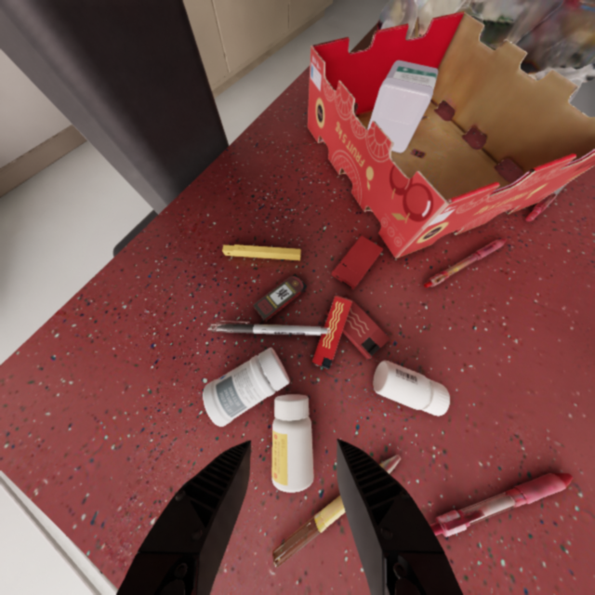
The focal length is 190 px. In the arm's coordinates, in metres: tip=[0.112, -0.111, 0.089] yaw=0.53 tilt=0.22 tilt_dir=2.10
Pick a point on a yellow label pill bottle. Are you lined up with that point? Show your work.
Yellow label pill bottle: pixel (292, 436)
Going straight down, the gripper lands at: (294, 439)
Gap right in the image ≈ -0.002 m
Gap up in the image ≈ 0.001 m
Image right, in the arm's axes = (cos(yaw), sin(yaw)) = (cos(0.53), sin(0.53)) = (0.863, 0.506)
Image up, in the arm's axes = (-sin(yaw), cos(yaw)) = (-0.506, 0.863)
Move = gap right × image right + gap up × image up = -0.002 × (0.863, 0.506) + 0.001 × (-0.506, 0.863) = (-0.002, 0.000) m
New position = tip + move = (0.112, -0.111) + (-0.002, 0.000) = (0.110, -0.111) m
Distance to move = √((-0.002)² + 0.000²) = 0.002 m
Lined up (within 0.02 m)? 0.002 < 0.02, so yes
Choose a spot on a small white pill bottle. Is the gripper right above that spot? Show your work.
Small white pill bottle: pixel (408, 382)
Going straight down, the gripper lands at: (294, 439)
Gap right in the image ≈ 0.106 m
Gap up in the image ≈ 0.042 m
Image right, in the arm's axes = (cos(yaw), sin(yaw)) = (cos(0.53), sin(0.53)) = (0.863, 0.506)
Image up, in the arm's axes = (-sin(yaw), cos(yaw)) = (-0.506, 0.863)
Move = gap right × image right + gap up × image up = 0.106 × (0.863, 0.506) + 0.042 × (-0.506, 0.863) = (0.070, 0.090) m
New position = tip + move = (0.112, -0.111) + (0.070, 0.090) = (0.182, -0.021) m
Distance to move = √(0.070² + 0.090²) = 0.114 m
Lined up (within 0.02 m)? 0.114 ≥ 0.02, so no
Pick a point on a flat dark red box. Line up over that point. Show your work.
Flat dark red box: pixel (356, 321)
Going straight down, the gripper lands at: (294, 439)
Gap right in the image ≈ 0.071 m
Gap up in the image ≈ 0.105 m
Image right, in the arm's axes = (cos(yaw), sin(yaw)) = (cos(0.53), sin(0.53)) = (0.863, 0.506)
Image up, in the arm's axes = (-sin(yaw), cos(yaw)) = (-0.506, 0.863)
Move = gap right × image right + gap up × image up = 0.071 × (0.863, 0.506) + 0.105 × (-0.506, 0.863) = (0.008, 0.127) m
New position = tip + move = (0.112, -0.111) + (0.008, 0.127) = (0.120, 0.016) m
Distance to move = √(0.008² + 0.127²) = 0.127 m
Lined up before moving (within 0.02 m)? 0.127 ≥ 0.02, so no
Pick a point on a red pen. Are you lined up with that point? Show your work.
Red pen: pixel (521, 492)
Going straight down, the gripper lands at: (294, 439)
Gap right in the image ≈ 0.202 m
Gap up in the image ≈ -0.051 m
Image right, in the arm's axes = (cos(yaw), sin(yaw)) = (cos(0.53), sin(0.53)) = (0.863, 0.506)
Image up, in the arm's axes = (-sin(yaw), cos(yaw)) = (-0.506, 0.863)
Move = gap right × image right + gap up × image up = 0.202 × (0.863, 0.506) + (-0.051) × (-0.506, 0.863) = (0.200, 0.058) m
New position = tip + move = (0.112, -0.111) + (0.200, 0.058) = (0.312, -0.053) m
Distance to move = √(0.200² + 0.058²) = 0.208 m
Lined up (within 0.02 m)? 0.208 ≥ 0.02, so no
